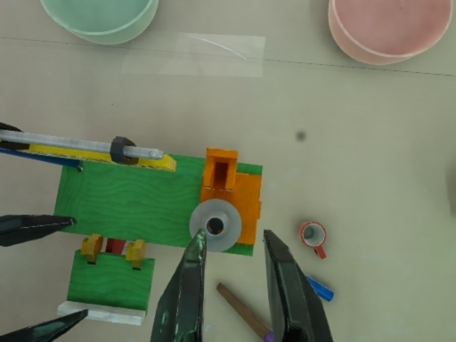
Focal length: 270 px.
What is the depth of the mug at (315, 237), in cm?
30.4
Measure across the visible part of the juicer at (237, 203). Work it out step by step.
Real size ≈ 5.5 cm
Edge pixels: (200, 196), (260, 208)
Apparent size = √((260 − 200)² + (208 − 196)²) = 61 px
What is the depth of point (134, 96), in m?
0.337
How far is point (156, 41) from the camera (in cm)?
34.4
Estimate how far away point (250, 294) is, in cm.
31.3
